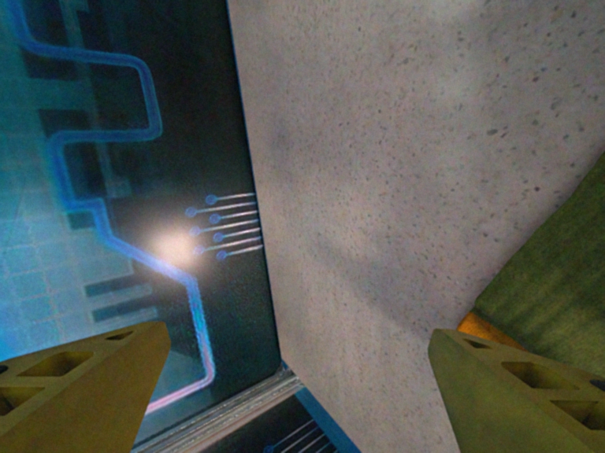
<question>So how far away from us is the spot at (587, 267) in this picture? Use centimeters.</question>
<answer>11.9</answer>
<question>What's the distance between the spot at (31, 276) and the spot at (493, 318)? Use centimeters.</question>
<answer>54.9</answer>
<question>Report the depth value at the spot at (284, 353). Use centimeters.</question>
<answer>53.9</answer>
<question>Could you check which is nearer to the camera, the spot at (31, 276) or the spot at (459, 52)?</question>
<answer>spot at (459, 52)</answer>
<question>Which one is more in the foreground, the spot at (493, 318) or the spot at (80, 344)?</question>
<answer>spot at (80, 344)</answer>
